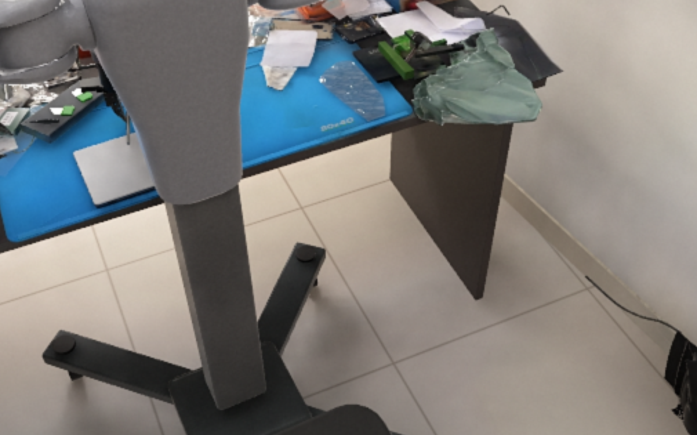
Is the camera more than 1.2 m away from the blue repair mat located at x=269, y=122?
Yes
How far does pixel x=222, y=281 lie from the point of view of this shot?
The photo places pixel x=222, y=281 at a depth of 1.60 m.
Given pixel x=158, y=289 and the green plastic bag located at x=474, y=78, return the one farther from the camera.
Seen from the camera, of pixel x=158, y=289 and the green plastic bag located at x=474, y=78 the further one is pixel x=158, y=289.
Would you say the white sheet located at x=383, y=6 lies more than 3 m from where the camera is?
No
